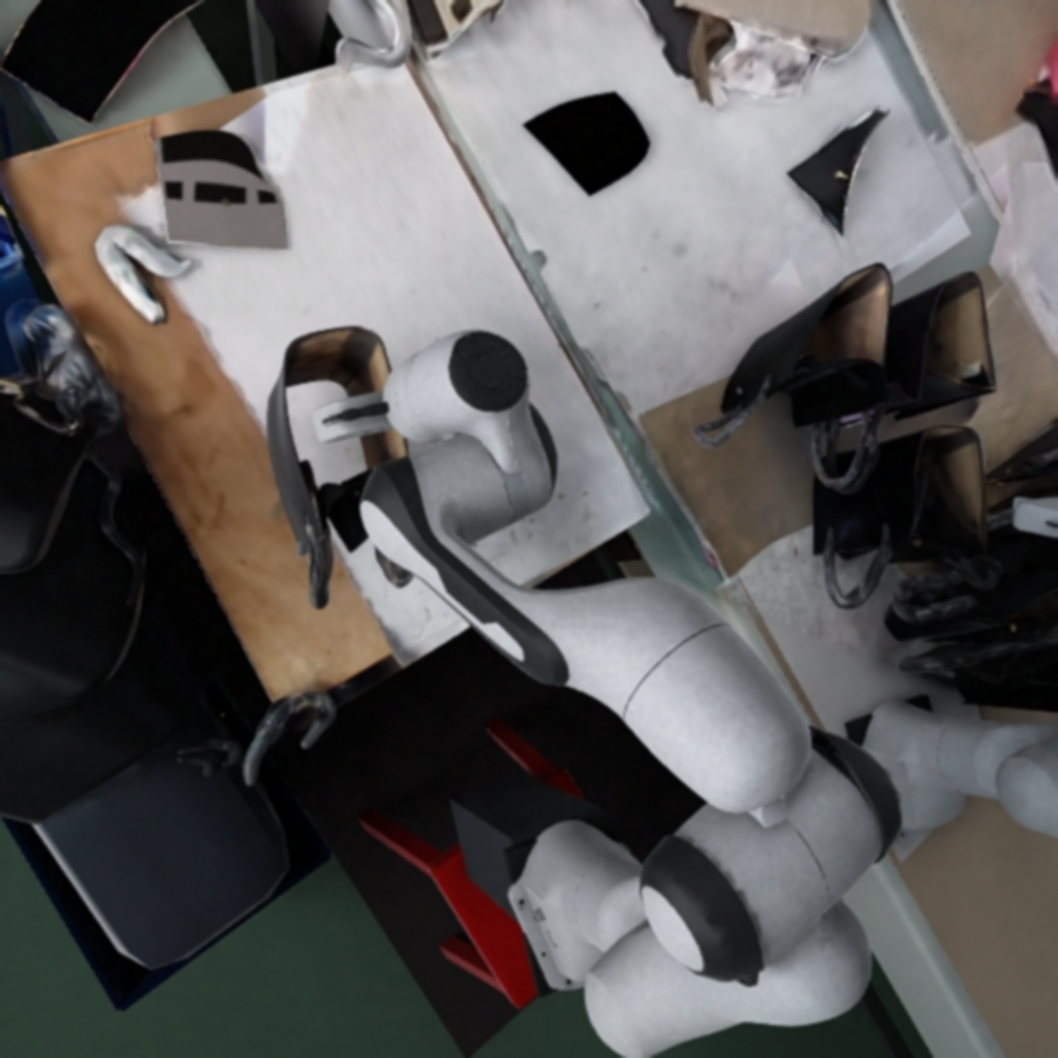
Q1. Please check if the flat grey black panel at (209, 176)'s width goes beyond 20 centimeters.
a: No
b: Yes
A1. a

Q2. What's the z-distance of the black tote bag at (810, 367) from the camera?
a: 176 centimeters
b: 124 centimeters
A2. b

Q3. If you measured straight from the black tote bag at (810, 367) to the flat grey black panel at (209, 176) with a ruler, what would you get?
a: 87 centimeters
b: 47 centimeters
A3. a

